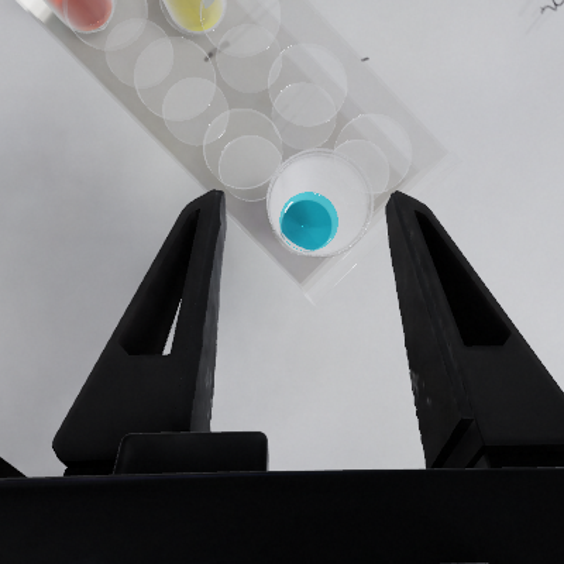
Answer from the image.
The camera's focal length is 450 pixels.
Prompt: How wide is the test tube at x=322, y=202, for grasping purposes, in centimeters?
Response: About 3.0 cm

